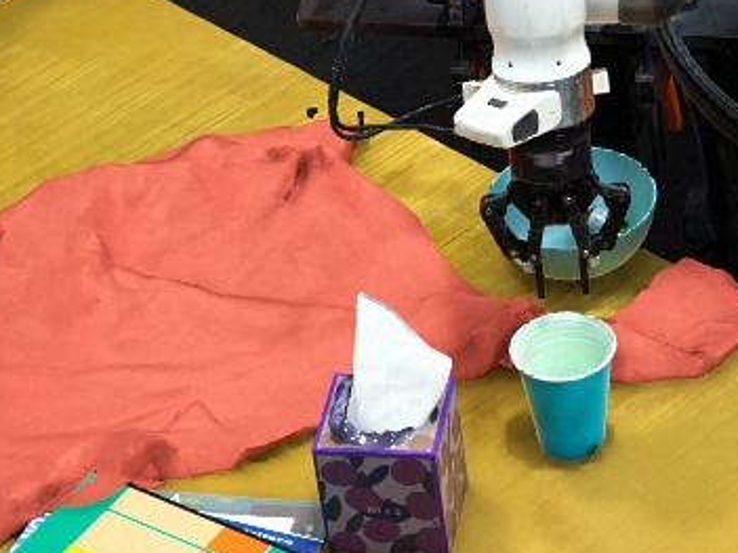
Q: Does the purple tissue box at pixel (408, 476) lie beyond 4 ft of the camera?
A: Yes.
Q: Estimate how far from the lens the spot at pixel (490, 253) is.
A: 10.3 ft.
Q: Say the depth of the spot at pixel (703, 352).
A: 9.7 ft.
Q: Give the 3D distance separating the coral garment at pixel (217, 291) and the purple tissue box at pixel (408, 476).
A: 1.5 ft.
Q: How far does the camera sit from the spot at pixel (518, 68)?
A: 8.9 ft.
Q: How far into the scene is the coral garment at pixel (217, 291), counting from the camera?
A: 10.3 ft.
